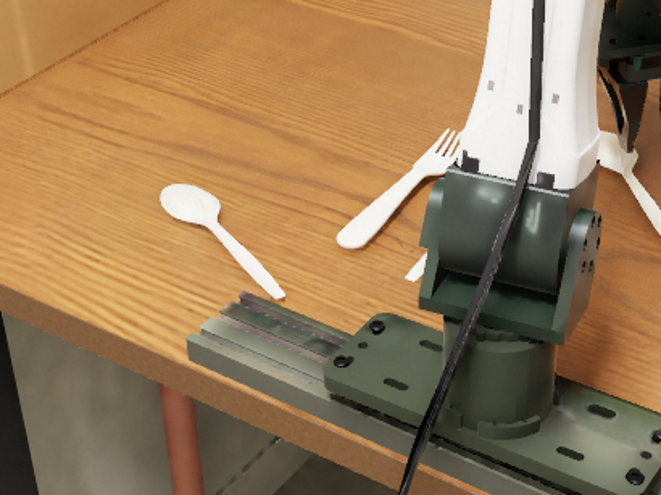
### does the point at (63, 421) exceed 2300 millimetres in distance from the camera
Return a boolean.
false

### How far from the white fork at (407, 184) is the white spoon at (611, 144), in millimetres? Just the number.
161

### How far into the scene is the point at (215, 216), counting from the camera, in millimetres? Just the number.
1062

### Depth to the white spoon at (611, 144), please. Measure in millimetres. Just the number.
1109

